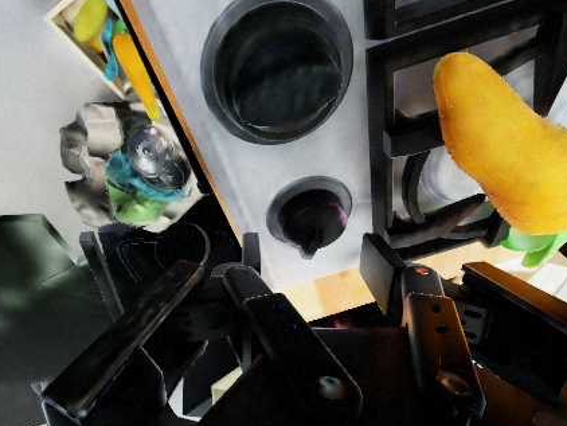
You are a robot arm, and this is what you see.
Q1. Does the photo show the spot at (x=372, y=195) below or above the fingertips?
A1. above

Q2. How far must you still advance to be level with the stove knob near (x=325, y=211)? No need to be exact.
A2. 1cm

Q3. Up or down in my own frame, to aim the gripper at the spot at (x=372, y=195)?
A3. up

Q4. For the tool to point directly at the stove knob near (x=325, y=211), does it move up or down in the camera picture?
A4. up

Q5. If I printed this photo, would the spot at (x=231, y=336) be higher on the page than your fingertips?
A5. no

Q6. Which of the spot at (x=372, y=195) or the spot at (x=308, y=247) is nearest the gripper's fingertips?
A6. the spot at (x=308, y=247)

